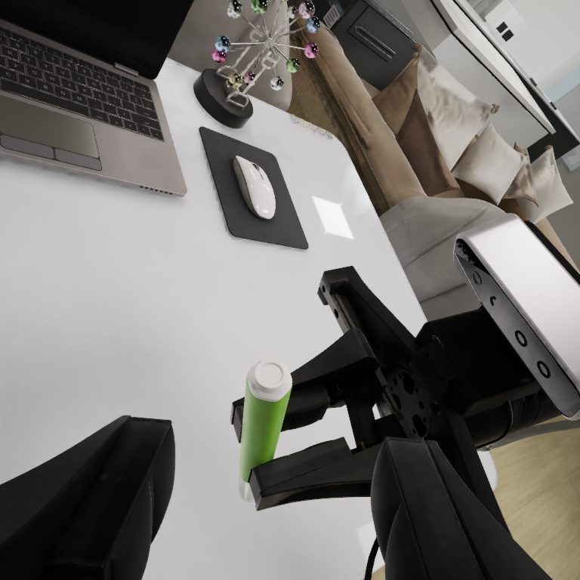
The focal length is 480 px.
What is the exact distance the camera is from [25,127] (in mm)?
480

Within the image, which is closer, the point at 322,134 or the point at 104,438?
the point at 104,438

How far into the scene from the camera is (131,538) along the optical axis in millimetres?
80

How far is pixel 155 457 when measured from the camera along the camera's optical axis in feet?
0.325

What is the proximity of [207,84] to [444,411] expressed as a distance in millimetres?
679

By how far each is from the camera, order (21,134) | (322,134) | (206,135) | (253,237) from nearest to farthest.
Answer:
(21,134) < (253,237) < (206,135) < (322,134)

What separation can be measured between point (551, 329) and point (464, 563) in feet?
0.341

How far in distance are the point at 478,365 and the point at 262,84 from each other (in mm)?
892

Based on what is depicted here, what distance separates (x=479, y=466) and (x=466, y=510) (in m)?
0.117

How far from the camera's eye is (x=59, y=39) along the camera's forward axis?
575mm

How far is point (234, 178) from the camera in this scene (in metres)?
0.700

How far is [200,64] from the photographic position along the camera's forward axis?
952 mm

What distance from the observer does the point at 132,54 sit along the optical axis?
62.8cm

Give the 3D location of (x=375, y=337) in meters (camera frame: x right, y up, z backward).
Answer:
(0.044, -0.024, -0.243)

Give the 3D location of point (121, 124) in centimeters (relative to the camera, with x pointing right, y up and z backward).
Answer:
(-20.4, 20.1, -57.8)

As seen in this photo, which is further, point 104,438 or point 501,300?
point 501,300

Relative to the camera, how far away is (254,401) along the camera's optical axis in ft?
0.488

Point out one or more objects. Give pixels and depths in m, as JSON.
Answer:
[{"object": "white computer mouse", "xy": [259, 188], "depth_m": 0.684}, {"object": "green marker pen", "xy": [262, 441], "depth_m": 0.173}]
